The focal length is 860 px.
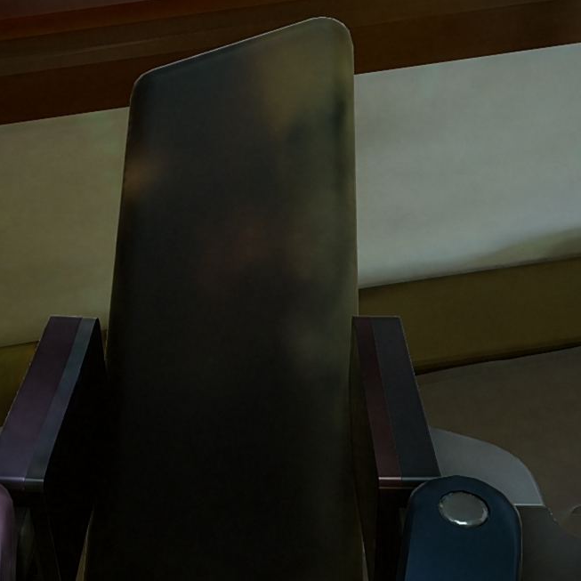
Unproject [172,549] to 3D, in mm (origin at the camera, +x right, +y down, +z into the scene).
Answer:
(-17, 37, 124)

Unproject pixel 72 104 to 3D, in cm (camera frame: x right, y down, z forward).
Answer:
(-6.2, -5.3, 24.2)

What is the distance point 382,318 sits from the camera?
0.128 metres

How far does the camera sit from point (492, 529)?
0.088 meters

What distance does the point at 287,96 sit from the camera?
15.8 cm

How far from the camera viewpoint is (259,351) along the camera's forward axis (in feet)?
0.450

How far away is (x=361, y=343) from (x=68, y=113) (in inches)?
6.11

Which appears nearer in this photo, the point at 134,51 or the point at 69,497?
the point at 69,497

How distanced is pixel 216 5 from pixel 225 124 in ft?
0.270

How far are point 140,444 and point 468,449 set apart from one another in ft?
0.166

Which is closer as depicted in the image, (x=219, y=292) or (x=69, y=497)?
(x=69, y=497)

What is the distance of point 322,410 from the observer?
13.3 centimetres

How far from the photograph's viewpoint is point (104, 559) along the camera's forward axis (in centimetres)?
12.3

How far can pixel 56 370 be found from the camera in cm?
11.5

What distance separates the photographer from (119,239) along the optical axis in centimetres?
14.6

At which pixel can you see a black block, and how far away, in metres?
[234,246], 0.145 metres

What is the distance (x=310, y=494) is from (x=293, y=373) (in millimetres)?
19

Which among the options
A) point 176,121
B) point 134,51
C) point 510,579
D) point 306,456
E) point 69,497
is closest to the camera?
point 510,579
